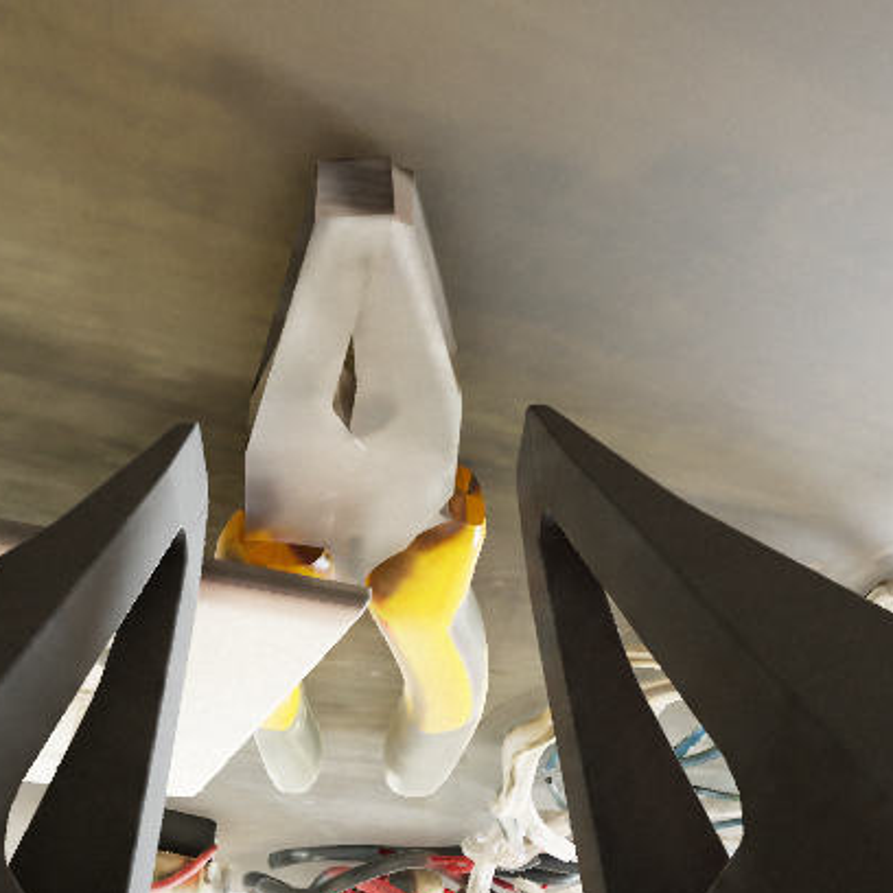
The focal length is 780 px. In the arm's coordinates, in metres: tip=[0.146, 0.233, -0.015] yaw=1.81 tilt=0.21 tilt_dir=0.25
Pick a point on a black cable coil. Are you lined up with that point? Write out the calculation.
Black cable coil: at (421, 876)
Where the gripper would land: (361, 399)
Error right in the image ≈ 0.031 m
Error up in the image ≈ -0.337 m
Image right, in the arm's axes = (cos(yaw), sin(yaw)) = (cos(1.81), sin(1.81)) = (-0.237, 0.972)
Image up, in the arm's axes = (-sin(yaw), cos(yaw)) = (-0.972, -0.237)
Move = error right * image right + error up * image up = 0.031 * (-0.237, 0.972) + (-0.337) * (-0.972, -0.237) = (0.320, 0.110) m
Goal = tip + move = (0.146, 0.233) + (0.320, 0.110) = (0.466, 0.343) m
Length of the move = sqrt(0.320^2 + 0.110^2) = 0.338 m
Lined up (within 0.02 m)? 0.338 >= 0.02, so no
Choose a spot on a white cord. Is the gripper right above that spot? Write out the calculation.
White cord: at (482, 854)
Where the gripper would land: (361, 399)
Error right in the image ≈ 0.044 m
Error up in the image ≈ -0.224 m
Image right, in the arm's axes = (cos(yaw), sin(yaw)) = (cos(1.81), sin(1.81)) = (-0.237, 0.972)
Image up, in the arm's axes = (-sin(yaw), cos(yaw)) = (-0.972, -0.237)
Move = error right * image right + error up * image up = 0.044 * (-0.237, 0.972) + (-0.224) * (-0.972, -0.237) = (0.207, 0.096) m
Goal = tip + move = (0.146, 0.233) + (0.207, 0.096) = (0.353, 0.329) m
Length of the move = sqrt(0.207^2 + 0.096^2) = 0.228 m
Lined up (within 0.02 m)? 0.228 >= 0.02, so no
